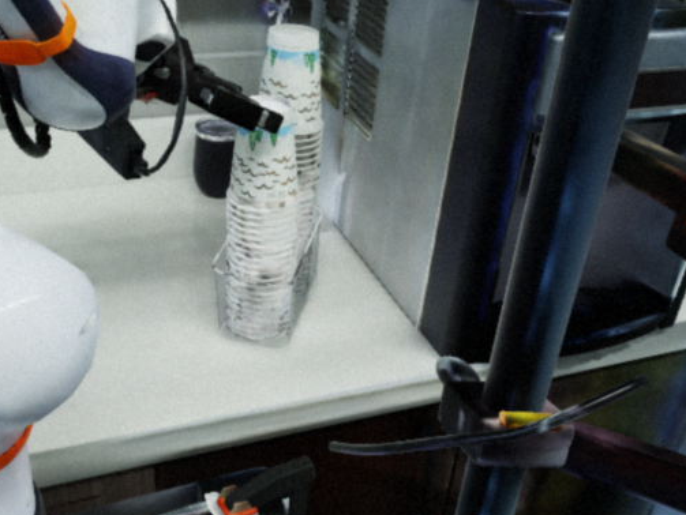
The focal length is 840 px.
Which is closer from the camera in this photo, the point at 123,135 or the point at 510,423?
the point at 510,423

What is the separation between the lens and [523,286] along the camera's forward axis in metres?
0.349

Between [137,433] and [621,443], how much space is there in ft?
2.150

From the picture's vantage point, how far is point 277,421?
99.4 cm

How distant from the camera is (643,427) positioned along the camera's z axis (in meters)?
1.332

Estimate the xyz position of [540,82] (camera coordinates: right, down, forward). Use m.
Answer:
(0.203, -0.180, 0.880)

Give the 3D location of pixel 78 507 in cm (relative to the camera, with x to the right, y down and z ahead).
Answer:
(-30.3, 28.6, 95.0)

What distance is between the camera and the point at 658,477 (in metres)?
0.373

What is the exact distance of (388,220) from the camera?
116.5cm

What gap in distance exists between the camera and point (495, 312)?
1.117m

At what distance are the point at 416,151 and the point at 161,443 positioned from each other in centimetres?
47.0

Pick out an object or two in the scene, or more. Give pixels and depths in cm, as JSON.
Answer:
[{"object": "container", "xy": [240, 301], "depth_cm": 102.8}]

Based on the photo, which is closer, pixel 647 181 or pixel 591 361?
pixel 647 181

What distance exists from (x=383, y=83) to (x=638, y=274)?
0.436 metres

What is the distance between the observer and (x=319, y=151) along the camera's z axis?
1.085 m

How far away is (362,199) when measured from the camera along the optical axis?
48.68 inches

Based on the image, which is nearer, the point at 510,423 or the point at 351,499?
the point at 510,423

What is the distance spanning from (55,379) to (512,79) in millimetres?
599
